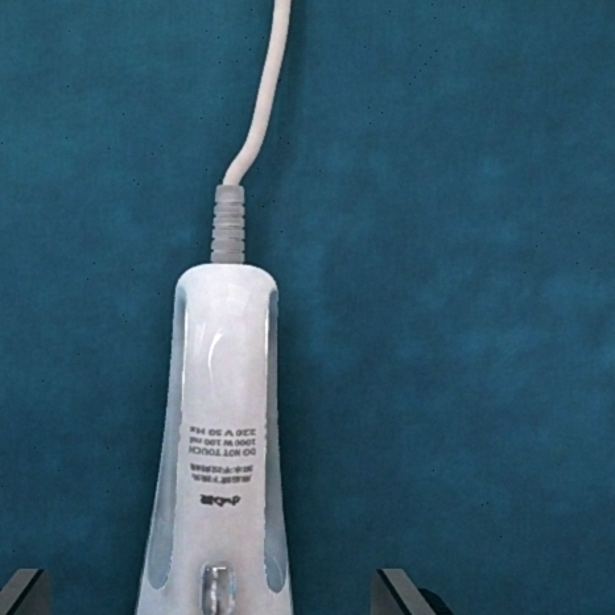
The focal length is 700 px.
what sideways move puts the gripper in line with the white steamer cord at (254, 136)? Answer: 1.5 cm to the right, more or less.
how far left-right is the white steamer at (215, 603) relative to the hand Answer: Maybe 0.1 cm to the right.
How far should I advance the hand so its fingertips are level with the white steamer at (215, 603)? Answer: Close to 4.2 cm.
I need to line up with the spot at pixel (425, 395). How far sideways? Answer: 9.5 cm to the right, roughly.
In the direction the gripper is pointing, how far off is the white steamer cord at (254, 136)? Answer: Estimated 9.9 cm.
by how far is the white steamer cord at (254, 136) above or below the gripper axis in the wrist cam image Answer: Go 14.0 cm up.
